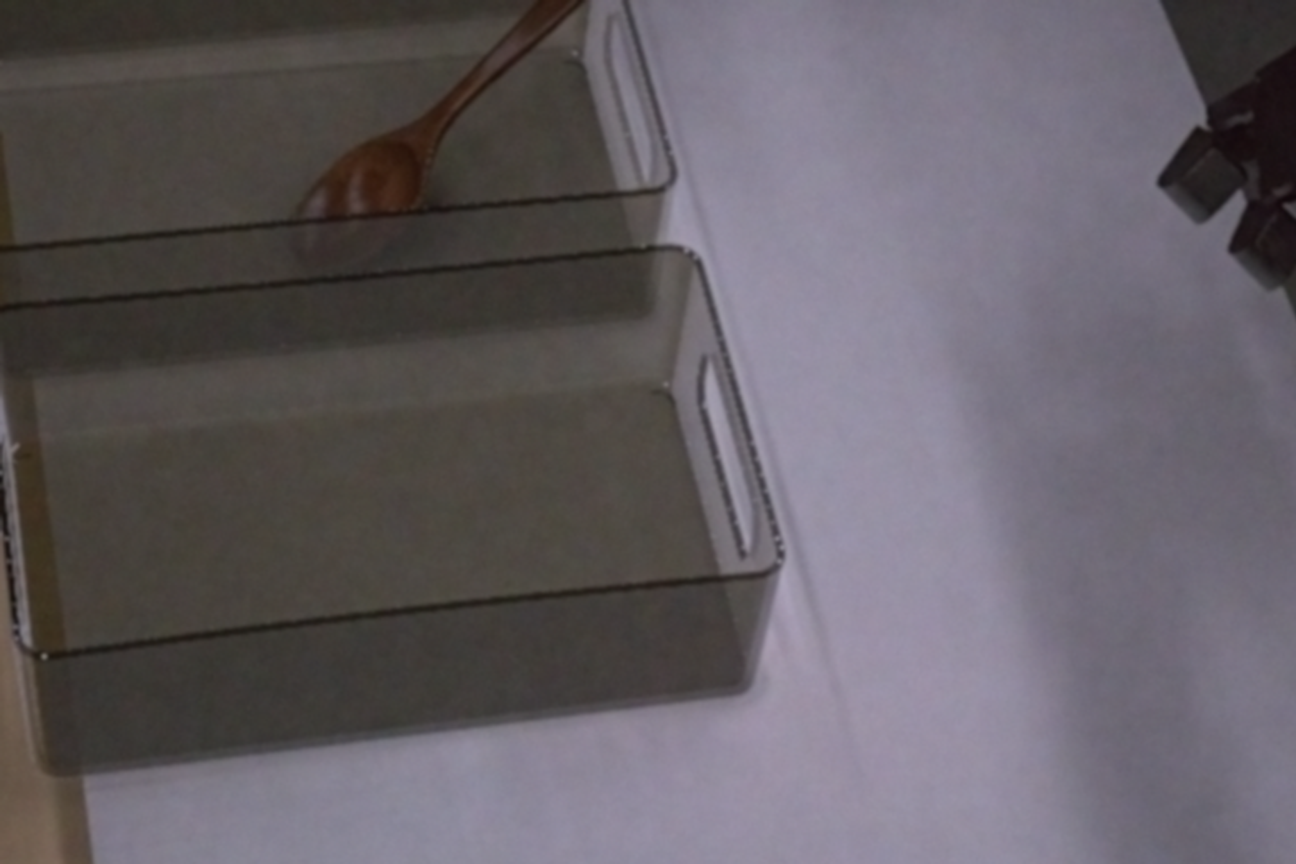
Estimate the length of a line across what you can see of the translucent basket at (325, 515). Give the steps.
Actual size ≈ 17.1 cm
Opposite edges: (362, 272), (414, 736)
Size in pixels = √((414 − 362)² + (736 − 272)²) = 467 px
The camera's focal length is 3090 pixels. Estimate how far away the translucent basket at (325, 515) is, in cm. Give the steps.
Distance from the camera = focal length × actual size / size in pixels = 3090 × 17.1 / 467 = 113.1 cm
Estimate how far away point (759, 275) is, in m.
1.235
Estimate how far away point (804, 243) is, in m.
1.248
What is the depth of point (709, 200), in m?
1.257
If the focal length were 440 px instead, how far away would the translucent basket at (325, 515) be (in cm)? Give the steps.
Distance from the camera = focal length × actual size / size in pixels = 440 × 17.1 / 467 = 16.1 cm
